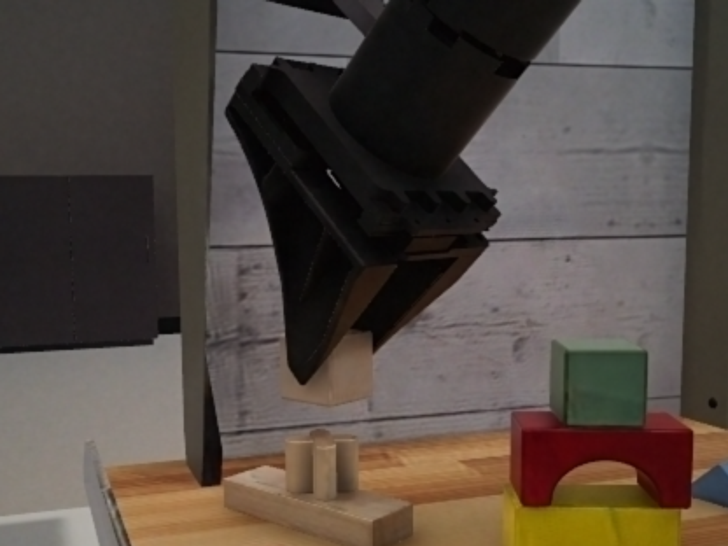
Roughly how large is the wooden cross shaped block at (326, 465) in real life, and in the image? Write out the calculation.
True size: about 3.3 cm
Opposite edges: (285, 465), (358, 465)
Size in pixels = 358 - 285 = 73 px
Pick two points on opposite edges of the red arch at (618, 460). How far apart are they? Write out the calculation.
True size: about 6.5 cm
Opposite edges: (509, 460), (693, 460)
Size in pixels = 693 - 509 = 184 px
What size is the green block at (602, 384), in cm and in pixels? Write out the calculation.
True size: about 3.6 cm
Opposite edges: (549, 384), (647, 384)
Size in pixels = 647 - 549 = 98 px
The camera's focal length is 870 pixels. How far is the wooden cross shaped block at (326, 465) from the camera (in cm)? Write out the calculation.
Distance = focal length * true size / size in pixels = 870 * 3.3 / 73 = 39.3 cm
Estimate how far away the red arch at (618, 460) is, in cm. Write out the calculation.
Distance = focal length * true size / size in pixels = 870 * 6.5 / 184 = 30.7 cm
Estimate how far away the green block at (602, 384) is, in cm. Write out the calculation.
Distance = focal length * true size / size in pixels = 870 * 3.6 / 98 = 32.0 cm
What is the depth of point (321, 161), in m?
0.34
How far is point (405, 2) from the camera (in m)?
0.31
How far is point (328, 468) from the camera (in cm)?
37.3
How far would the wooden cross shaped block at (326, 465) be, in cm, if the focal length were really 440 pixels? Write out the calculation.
Distance = focal length * true size / size in pixels = 440 * 3.3 / 73 = 19.9 cm
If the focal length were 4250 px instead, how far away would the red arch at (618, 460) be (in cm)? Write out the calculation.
Distance = focal length * true size / size in pixels = 4250 * 6.5 / 184 = 150.1 cm
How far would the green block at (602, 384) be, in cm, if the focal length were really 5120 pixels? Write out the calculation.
Distance = focal length * true size / size in pixels = 5120 * 3.6 / 98 = 188.1 cm
